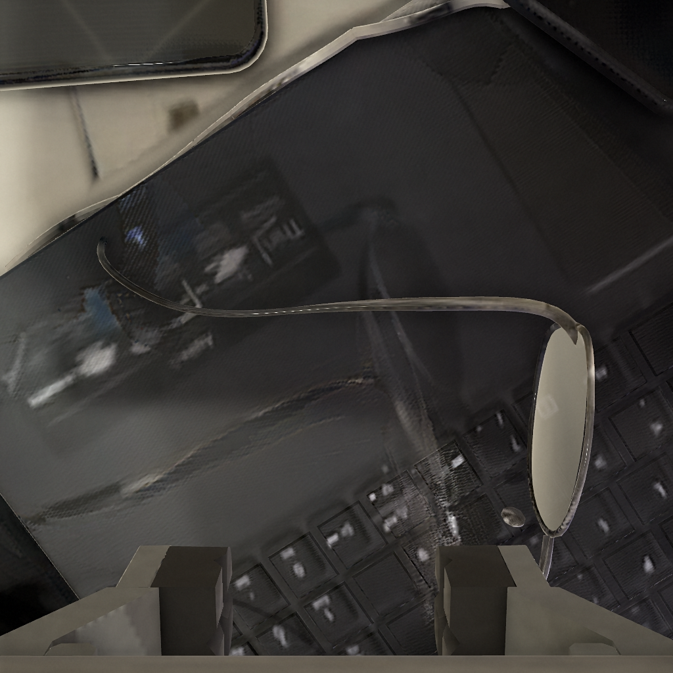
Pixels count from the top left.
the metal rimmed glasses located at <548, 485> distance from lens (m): 0.20
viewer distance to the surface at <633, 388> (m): 0.22
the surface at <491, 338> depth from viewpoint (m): 0.22
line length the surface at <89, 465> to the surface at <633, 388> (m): 0.15
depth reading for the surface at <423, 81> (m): 0.21
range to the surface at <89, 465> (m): 0.23
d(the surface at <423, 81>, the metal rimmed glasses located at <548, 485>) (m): 0.11
